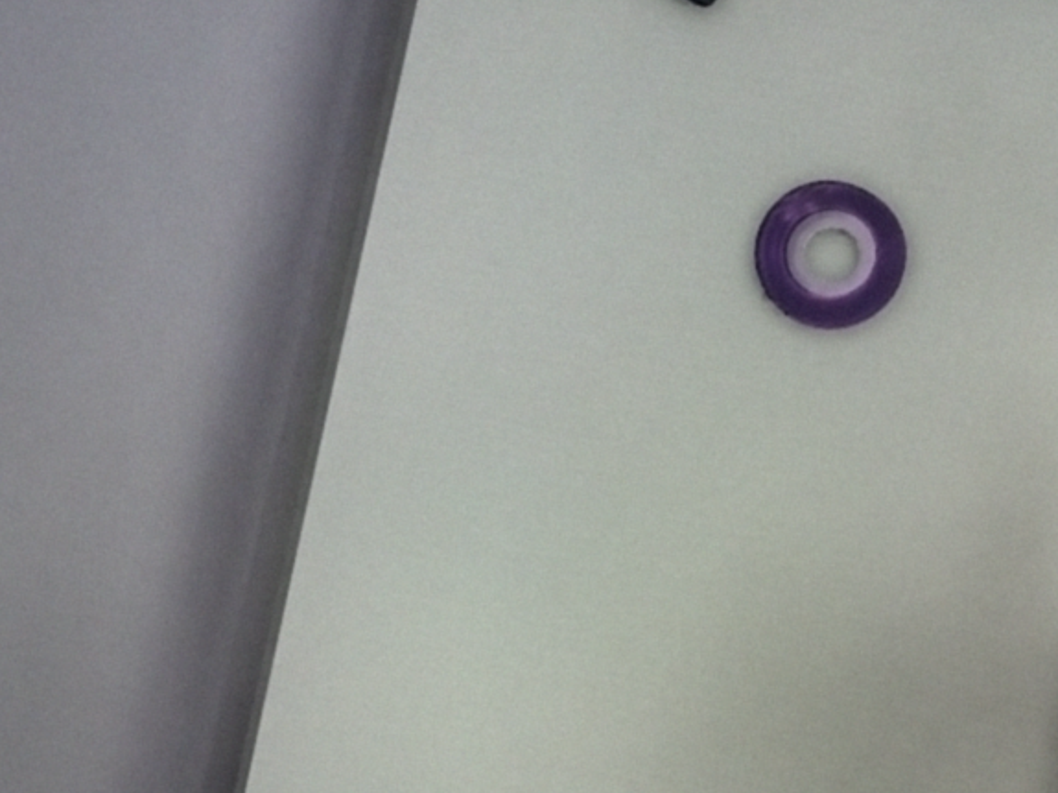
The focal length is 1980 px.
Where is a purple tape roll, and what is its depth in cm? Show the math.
Location: (782, 284)
Edges: (761, 221), (897, 289)
Span in the image = √((897 - 761)² + (289 - 221)²) = 152 px
Physical span ≈ 7.0 cm
Distance = focal length × physical span / span in the image = 1980 × 7.0 / 152 = 91.2 cm
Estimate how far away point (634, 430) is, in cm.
91.9
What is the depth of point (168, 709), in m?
0.895
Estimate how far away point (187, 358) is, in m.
0.847
